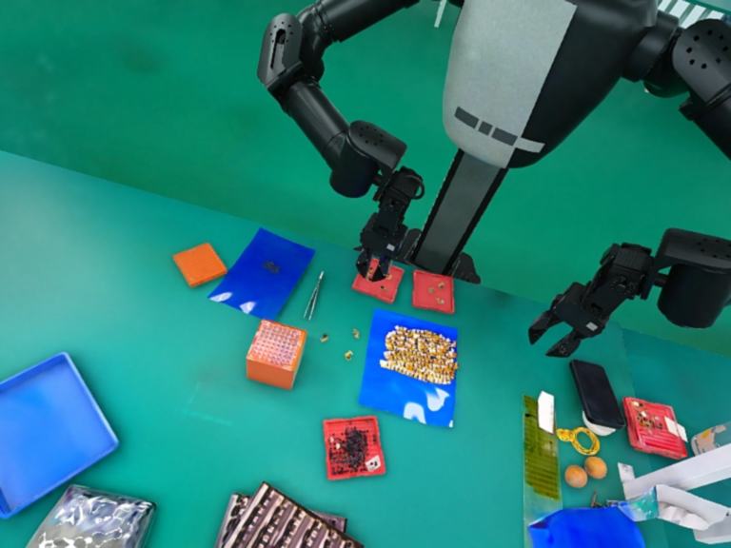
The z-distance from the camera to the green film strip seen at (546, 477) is 81 cm.
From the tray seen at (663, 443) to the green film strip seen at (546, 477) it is 27 cm.
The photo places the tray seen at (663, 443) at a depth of 86 cm.
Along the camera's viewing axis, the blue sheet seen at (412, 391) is 86 cm out.
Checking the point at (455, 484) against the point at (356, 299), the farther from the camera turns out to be the point at (356, 299).
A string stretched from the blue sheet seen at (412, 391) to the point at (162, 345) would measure 49 cm.
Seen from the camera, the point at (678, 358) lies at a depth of 104 cm.
